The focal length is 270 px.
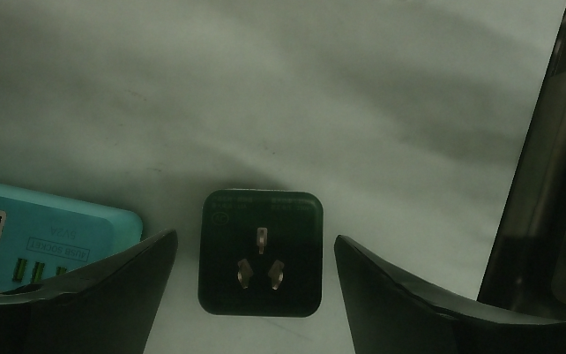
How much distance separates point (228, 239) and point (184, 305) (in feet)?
0.286

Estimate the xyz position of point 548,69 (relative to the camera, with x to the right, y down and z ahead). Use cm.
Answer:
(20.7, -8.5, 21.7)

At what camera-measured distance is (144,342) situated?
0.354 ft

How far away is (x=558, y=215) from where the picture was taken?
7.42 inches

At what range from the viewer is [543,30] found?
0.653 feet

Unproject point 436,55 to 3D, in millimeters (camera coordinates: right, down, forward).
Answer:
(109, -87, 193)

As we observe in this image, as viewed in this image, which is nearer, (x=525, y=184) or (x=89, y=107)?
(x=89, y=107)

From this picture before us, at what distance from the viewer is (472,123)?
0.193m

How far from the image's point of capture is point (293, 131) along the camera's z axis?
184mm

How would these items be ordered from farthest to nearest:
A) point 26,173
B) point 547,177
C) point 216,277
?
point 547,177
point 26,173
point 216,277

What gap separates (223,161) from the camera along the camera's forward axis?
18.0 centimetres

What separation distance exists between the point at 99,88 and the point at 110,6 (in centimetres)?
5.9

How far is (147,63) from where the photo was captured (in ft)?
0.585

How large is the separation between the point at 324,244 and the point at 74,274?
139 millimetres

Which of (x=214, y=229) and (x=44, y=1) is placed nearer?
(x=214, y=229)

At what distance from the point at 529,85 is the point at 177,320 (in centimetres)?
29.1

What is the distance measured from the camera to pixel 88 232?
0.143m
